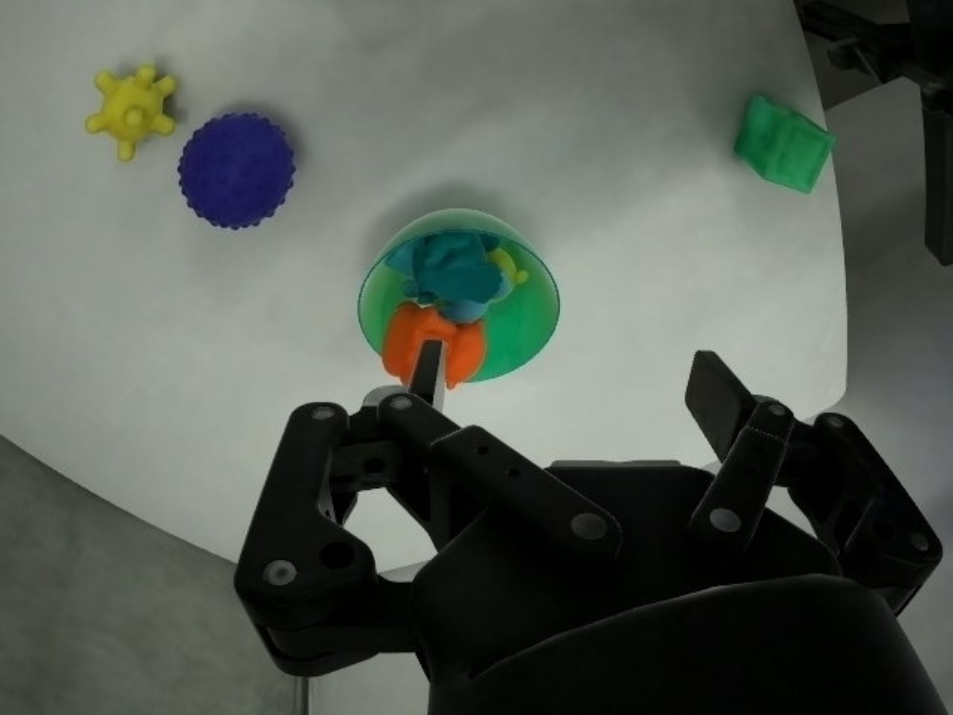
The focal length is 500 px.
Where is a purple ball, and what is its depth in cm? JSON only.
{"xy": [228, 186], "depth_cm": 27.4}
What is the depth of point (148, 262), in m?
0.40
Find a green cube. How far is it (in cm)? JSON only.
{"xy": [764, 130], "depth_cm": 30.7}
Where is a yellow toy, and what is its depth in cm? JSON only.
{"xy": [142, 102], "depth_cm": 25.3}
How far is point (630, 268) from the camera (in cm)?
44.3
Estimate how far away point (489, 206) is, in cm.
39.0
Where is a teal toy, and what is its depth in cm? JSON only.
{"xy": [453, 252], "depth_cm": 31.2}
